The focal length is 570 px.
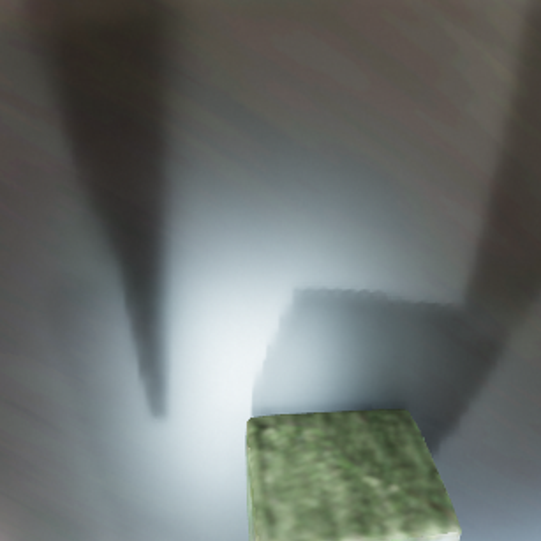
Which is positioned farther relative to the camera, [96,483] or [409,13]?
[96,483]

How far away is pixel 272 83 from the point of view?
76mm

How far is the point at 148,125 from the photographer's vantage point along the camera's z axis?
8.0 centimetres

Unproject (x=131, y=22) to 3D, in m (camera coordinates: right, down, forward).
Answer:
(-0.020, -0.036, 0.074)

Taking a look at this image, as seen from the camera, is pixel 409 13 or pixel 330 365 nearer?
pixel 409 13

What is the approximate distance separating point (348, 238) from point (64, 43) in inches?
2.03

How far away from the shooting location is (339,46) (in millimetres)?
74

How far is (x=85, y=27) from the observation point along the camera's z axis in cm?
7.4

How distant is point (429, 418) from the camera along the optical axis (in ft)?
0.32

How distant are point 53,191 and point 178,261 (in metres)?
0.02

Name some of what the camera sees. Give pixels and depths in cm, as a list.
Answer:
- green square block (340, 492): 7.6 cm

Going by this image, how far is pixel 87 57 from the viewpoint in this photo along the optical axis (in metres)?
0.08

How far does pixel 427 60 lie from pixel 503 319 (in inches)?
1.70

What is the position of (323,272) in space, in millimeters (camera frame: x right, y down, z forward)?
(8, 0, 87)

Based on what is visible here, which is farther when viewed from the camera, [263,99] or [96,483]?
[96,483]

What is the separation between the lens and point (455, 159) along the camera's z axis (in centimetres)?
7.8

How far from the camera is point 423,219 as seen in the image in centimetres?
8.2

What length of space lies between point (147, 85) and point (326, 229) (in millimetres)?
34
